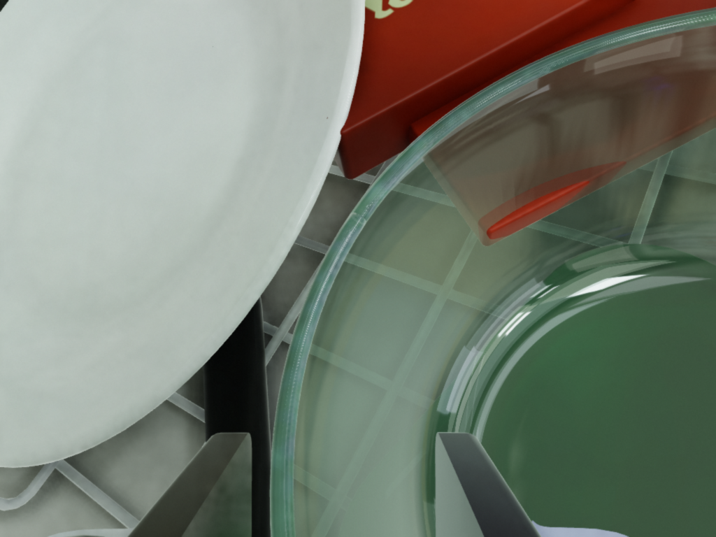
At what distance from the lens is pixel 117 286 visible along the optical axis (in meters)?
0.17

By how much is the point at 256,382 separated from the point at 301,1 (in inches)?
4.48

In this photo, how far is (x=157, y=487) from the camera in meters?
0.16

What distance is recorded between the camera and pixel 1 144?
0.770ft

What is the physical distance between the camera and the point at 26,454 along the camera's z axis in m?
0.14

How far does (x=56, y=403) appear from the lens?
154 mm

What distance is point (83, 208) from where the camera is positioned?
7.73 inches

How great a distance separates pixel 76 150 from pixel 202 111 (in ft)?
0.22

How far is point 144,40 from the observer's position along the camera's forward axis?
210mm

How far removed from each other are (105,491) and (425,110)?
0.487 ft

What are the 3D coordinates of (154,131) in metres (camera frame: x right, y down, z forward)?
(-0.072, -0.049, 0.189)

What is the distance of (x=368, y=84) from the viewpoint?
0.13m

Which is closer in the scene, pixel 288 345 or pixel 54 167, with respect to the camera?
pixel 288 345

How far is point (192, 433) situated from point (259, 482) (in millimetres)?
37

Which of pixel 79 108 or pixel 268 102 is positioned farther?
pixel 79 108

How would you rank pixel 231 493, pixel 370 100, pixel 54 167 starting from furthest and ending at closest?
pixel 54 167 → pixel 370 100 → pixel 231 493

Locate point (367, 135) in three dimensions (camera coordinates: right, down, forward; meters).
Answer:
(0.002, -0.033, 0.130)

